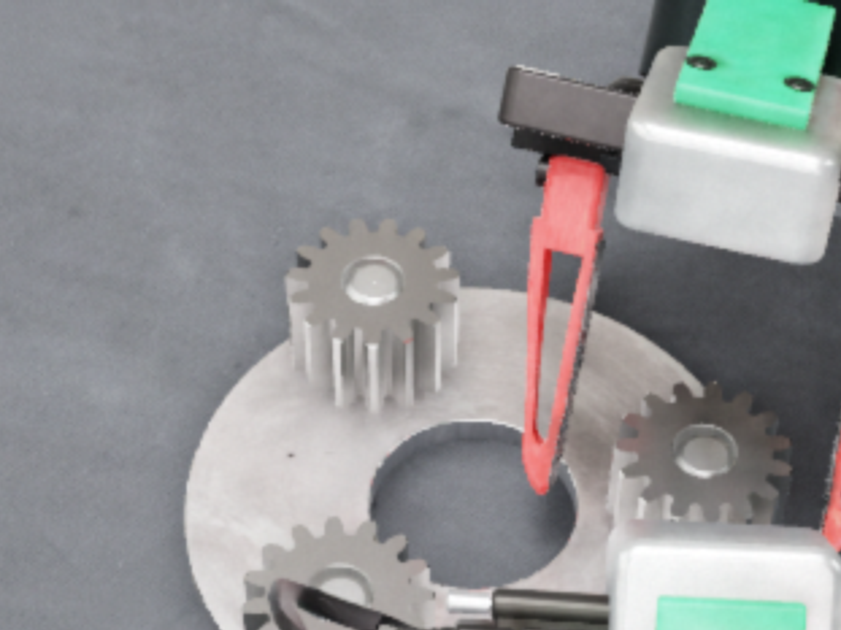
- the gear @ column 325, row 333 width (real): 4.2 centimetres
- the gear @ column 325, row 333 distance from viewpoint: 56.4 centimetres
